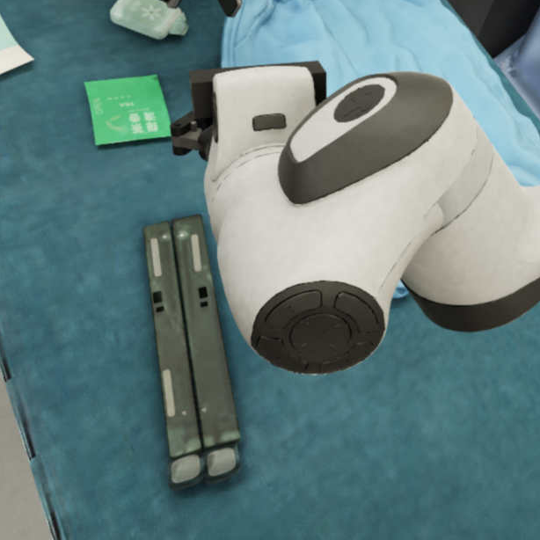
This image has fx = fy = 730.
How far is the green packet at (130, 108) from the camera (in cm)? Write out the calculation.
Physical span ≈ 8.3 cm
Opposite edges: (91, 113), (165, 104)
Span in the image = √((165 - 91)² + (113 - 104)²) = 75 px
Depth = focal length × physical span / span in the image = 730 × 8.3 / 75 = 80.8 cm
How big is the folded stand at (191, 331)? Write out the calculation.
Physical span ≈ 27.0 cm
Opposite edges: (180, 218), (206, 483)
Span in the image = √((206 - 180)² + (483 - 218)²) = 266 px
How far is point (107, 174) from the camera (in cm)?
80.8
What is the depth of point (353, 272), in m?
0.366
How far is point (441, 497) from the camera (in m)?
0.684
